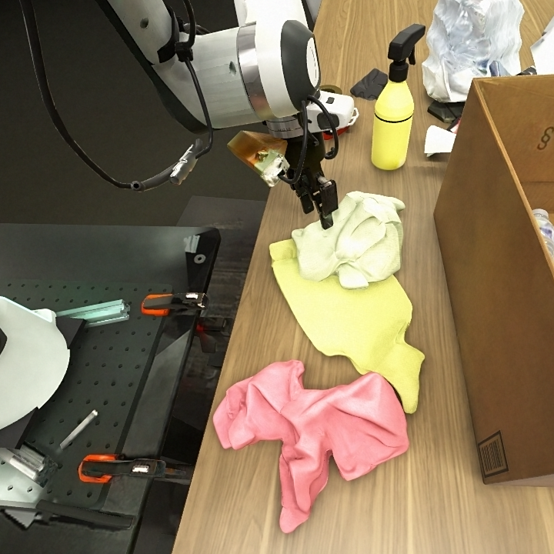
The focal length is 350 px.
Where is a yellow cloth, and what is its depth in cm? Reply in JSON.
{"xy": [325, 308], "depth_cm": 58.2}
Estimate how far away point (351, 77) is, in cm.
100.9
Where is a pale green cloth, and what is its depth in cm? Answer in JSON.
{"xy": [365, 238], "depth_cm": 58.1}
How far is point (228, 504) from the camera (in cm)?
43.9
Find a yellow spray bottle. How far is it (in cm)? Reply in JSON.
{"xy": [389, 115], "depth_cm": 66.4}
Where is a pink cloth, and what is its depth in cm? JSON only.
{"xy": [344, 423], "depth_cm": 44.3}
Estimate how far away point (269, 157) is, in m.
0.47
